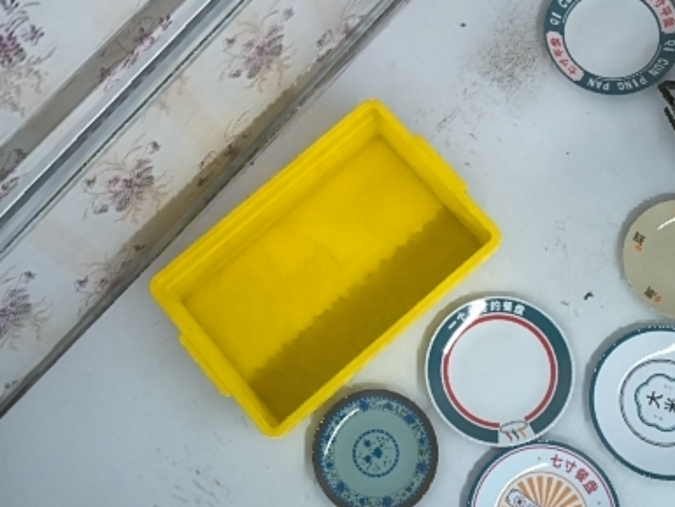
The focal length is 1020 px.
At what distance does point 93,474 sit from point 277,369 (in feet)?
0.854

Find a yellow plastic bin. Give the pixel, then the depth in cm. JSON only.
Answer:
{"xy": [337, 206], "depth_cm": 133.3}

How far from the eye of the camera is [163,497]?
4.215 feet

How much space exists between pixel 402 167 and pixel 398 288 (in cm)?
16.1

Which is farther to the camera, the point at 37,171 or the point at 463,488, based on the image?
the point at 463,488

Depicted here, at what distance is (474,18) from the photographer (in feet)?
4.493

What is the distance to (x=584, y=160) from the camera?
1.312 metres

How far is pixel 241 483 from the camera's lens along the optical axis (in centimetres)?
127.7

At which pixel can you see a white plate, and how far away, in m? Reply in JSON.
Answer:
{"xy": [630, 11], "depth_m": 1.342}

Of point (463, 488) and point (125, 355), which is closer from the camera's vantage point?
point (463, 488)

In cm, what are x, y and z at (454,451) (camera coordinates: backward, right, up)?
(-125.5, 14.4, -24.2)

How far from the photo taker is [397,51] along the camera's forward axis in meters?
1.372

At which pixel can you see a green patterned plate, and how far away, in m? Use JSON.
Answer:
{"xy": [360, 464], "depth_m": 1.261}

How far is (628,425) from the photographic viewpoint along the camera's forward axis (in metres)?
1.234

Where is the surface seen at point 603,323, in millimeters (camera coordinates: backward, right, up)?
(-1267, 334, -88)

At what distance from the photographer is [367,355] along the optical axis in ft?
3.910

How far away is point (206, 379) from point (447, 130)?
449mm

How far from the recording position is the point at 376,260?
1.313 m

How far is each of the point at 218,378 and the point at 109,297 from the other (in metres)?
0.235

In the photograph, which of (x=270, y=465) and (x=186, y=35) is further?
(x=270, y=465)
